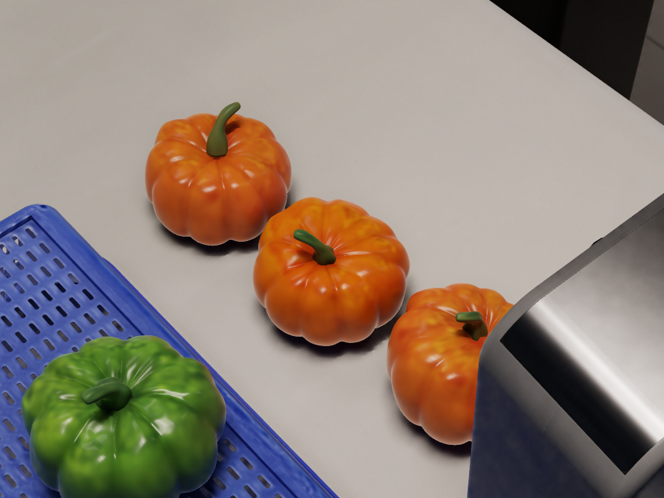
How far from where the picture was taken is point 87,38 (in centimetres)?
96.1

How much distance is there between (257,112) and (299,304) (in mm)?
181

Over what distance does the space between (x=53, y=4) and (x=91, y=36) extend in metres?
0.040

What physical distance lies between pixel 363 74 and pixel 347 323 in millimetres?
215

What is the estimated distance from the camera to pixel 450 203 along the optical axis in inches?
34.83

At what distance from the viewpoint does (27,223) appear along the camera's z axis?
2.420 feet

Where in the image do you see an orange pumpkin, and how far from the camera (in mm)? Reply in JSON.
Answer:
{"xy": [240, 166], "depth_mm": 833}

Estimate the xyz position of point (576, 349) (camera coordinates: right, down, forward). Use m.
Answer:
(0.044, 0.018, 0.269)

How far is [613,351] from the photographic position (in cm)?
26.8

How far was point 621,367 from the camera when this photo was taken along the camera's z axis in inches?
10.47

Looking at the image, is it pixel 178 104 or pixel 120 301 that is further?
pixel 178 104

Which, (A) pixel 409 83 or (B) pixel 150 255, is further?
(A) pixel 409 83

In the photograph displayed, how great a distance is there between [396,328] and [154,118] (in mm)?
241

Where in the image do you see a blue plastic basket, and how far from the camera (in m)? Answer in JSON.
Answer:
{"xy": [63, 259], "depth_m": 0.725}

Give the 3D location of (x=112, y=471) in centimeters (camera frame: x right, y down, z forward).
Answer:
(-8.7, 8.8, 60.1)

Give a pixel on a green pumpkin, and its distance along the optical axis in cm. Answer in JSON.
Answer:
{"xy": [116, 448], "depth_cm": 60.3}

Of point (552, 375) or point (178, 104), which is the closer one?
point (552, 375)

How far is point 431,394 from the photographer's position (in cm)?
74.7

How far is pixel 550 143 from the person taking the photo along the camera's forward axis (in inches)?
35.96

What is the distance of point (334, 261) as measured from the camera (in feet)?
2.600
